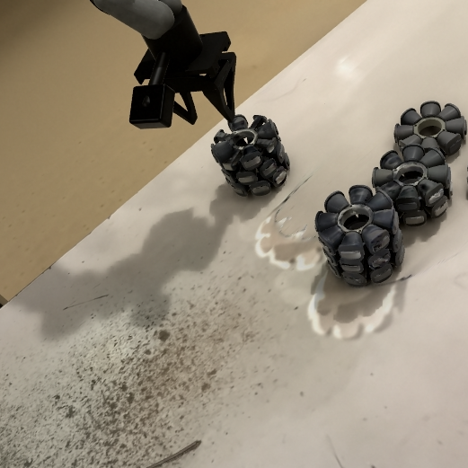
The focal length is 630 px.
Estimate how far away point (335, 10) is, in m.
2.530
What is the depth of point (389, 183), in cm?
71.4
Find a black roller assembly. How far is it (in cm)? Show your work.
Location: (351, 252)
Edge pixels: (318, 238), (393, 207)
Apparent size = √((393 − 318)² + (238 − 207)²) = 81 px
True size ≈ 8.7 cm
Depth = focal length × true size / apparent size = 630 × 8.7 / 81 = 67.7 cm
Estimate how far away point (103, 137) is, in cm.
253.0
